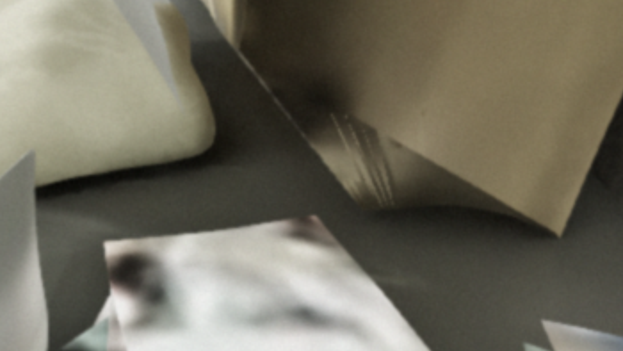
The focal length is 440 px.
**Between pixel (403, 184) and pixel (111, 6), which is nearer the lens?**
Pixel (403, 184), it seems.

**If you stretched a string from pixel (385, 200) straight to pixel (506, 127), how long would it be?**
Straight line: 0.043 m.

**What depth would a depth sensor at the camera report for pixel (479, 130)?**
That's 0.121 m.

